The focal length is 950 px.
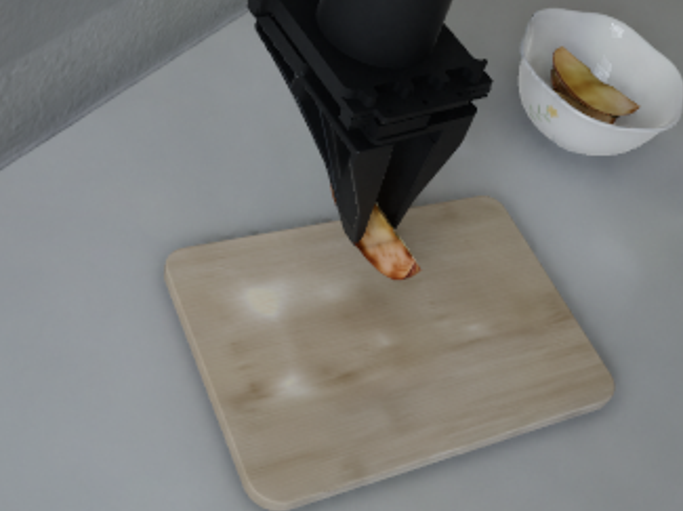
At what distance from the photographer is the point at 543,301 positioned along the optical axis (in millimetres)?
555

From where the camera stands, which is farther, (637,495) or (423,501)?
(637,495)

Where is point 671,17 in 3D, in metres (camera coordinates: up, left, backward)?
(0.206, -0.287, -0.812)

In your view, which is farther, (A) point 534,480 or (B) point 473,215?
(B) point 473,215

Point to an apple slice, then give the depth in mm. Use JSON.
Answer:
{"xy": [616, 106], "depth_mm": 647}

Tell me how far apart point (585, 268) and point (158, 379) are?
28.0cm

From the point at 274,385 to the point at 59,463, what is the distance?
4.18 inches

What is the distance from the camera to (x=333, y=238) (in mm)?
543

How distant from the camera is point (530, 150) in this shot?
653 mm

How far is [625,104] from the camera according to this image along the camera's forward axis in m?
0.648

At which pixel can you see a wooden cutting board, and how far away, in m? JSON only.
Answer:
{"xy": [312, 337], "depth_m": 0.497}

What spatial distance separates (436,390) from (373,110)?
0.163 m

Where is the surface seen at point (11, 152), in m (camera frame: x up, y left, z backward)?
(0.058, 0.185, -0.534)

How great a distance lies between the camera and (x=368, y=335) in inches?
19.98

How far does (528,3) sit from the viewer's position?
2.517 ft

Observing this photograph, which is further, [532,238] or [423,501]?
[532,238]

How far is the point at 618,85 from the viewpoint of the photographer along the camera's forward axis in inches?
27.14

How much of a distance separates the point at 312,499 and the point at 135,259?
0.162 meters

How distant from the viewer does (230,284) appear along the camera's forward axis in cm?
50.4
